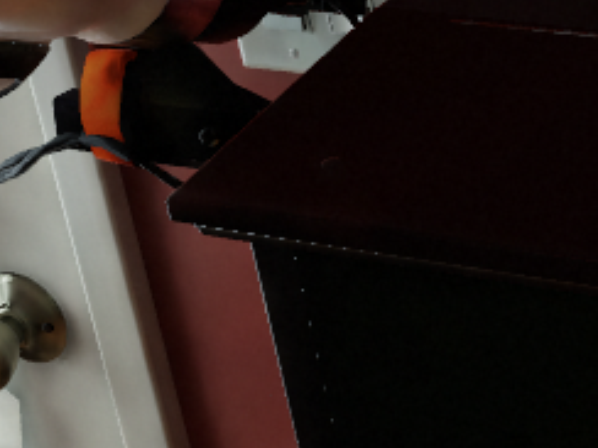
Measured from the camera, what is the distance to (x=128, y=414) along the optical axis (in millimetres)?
2135

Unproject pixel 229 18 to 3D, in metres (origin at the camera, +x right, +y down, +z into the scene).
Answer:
(-0.036, -0.105, 1.703)

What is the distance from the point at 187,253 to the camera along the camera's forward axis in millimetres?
2054

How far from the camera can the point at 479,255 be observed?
1.326m

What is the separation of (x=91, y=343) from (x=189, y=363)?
7.9 centimetres

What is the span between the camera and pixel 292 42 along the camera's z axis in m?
1.909

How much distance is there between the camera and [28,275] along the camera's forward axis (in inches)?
84.55

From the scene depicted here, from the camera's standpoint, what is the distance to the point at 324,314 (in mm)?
1414

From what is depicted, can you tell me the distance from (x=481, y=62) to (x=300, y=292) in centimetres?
12.9

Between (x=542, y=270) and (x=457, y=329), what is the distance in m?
0.077

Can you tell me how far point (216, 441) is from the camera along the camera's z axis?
6.992ft

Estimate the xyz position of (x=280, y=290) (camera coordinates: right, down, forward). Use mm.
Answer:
(-8, 29, 1443)

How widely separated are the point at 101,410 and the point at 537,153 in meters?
0.845

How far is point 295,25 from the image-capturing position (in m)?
1.895

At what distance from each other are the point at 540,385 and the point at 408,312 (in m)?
0.064

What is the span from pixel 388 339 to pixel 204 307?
0.677 m

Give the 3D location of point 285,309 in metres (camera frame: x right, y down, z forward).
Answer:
(-0.006, 0.037, 1.448)

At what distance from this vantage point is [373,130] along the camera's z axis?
1.423 metres
